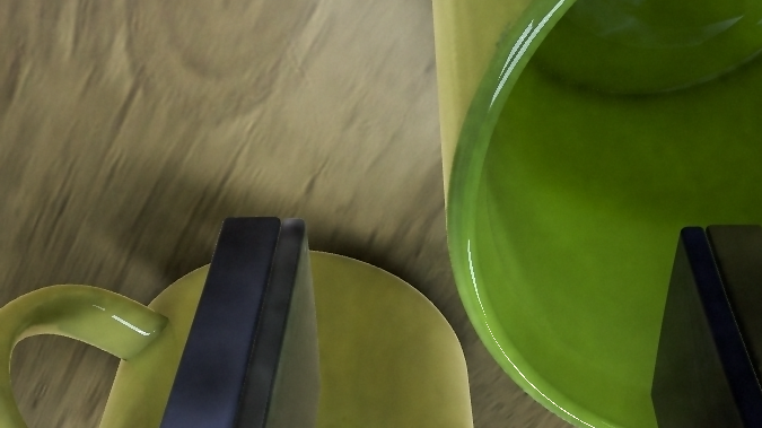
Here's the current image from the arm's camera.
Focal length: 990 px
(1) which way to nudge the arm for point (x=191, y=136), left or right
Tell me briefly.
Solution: Should be left.
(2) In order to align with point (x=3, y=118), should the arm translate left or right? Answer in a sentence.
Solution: For point (x=3, y=118), it's left.
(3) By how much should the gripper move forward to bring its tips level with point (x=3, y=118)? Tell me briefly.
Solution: About 10.8 cm.
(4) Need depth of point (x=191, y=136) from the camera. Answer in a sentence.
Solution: That's 20.7 cm.
